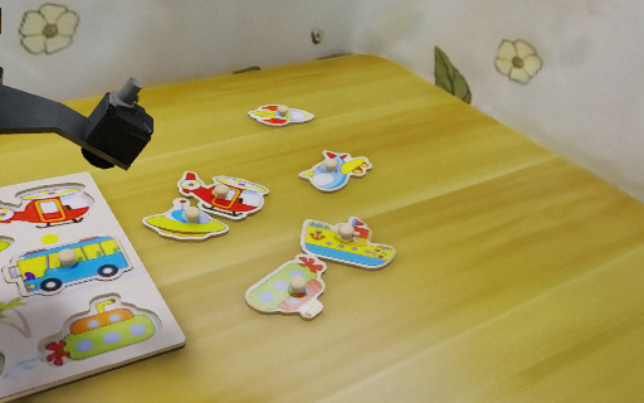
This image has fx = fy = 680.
<question>Determine whether the spot at (313, 156) is located at a distance greater than 100 cm from the camera. Reply YES or NO.</question>
<answer>NO</answer>
<question>Identify the one closer to the camera: the spot at (628, 271) or the spot at (54, 331).</question>
<answer>The spot at (54, 331)</answer>
<question>Compute the depth of the white vehicle puzzle board near (110, 341) in camera coordinates. Answer in centimetres.</question>
<answer>41.2 cm</answer>
<question>Distance of the spot at (102, 369) from camera < 60 cm? Reply YES or NO.</question>
<answer>YES</answer>
<question>Tell me how far into the scene the spot at (159, 397) sits, measured from the camera. Answer in centimetres.</question>
<answer>38.5 cm</answer>
<question>Camera-to-spot at (351, 82) range in centimetres?</question>
<answer>77.6 cm</answer>
